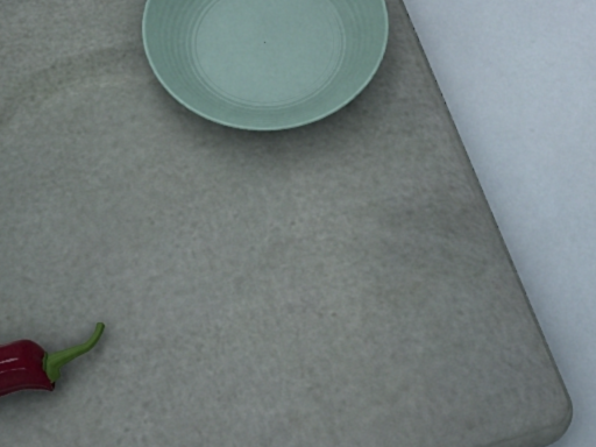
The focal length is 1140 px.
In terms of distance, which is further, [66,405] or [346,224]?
[346,224]

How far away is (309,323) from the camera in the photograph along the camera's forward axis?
0.823m

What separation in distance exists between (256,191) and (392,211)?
0.342ft

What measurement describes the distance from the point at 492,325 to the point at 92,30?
0.400m

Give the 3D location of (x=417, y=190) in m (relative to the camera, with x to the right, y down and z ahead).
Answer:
(0.091, -0.025, 0.868)

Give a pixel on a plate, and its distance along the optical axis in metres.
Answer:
(257,58), 0.912 metres

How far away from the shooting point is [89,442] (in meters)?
0.785

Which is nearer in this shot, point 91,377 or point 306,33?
point 91,377

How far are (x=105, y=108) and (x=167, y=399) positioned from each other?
24.4 centimetres

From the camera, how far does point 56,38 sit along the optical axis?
0.926 meters

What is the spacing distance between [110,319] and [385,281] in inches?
7.97

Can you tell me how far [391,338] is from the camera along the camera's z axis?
0.818 m

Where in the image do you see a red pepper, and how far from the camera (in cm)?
(26, 359), 77.5 cm

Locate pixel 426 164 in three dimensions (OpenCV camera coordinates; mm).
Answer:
(99, -45, 879)

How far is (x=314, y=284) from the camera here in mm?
835

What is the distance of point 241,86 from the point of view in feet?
2.954

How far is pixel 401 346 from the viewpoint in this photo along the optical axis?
815mm

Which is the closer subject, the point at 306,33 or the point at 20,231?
the point at 20,231

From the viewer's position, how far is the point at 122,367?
0.808 meters
